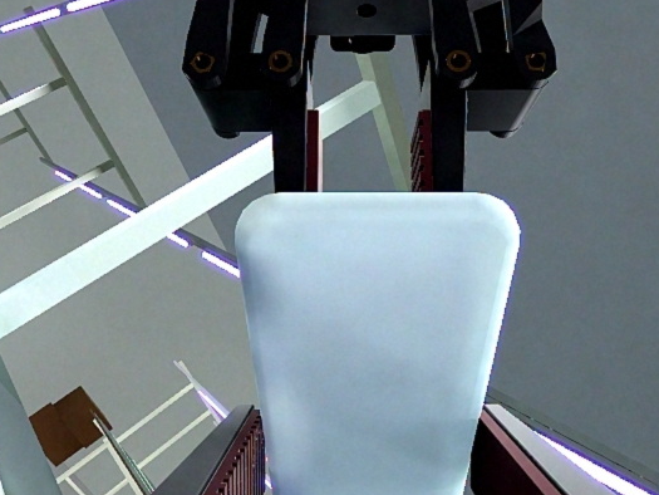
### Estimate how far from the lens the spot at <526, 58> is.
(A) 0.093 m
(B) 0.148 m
(B)

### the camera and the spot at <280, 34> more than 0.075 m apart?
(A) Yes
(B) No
(A)

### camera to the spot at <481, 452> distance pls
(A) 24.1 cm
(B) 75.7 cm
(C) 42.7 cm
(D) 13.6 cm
(D)

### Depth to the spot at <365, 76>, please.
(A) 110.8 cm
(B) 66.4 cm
(A)

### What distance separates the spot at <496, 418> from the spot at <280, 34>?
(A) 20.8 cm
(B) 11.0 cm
(B)

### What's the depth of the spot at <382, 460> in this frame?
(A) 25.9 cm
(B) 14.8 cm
(B)

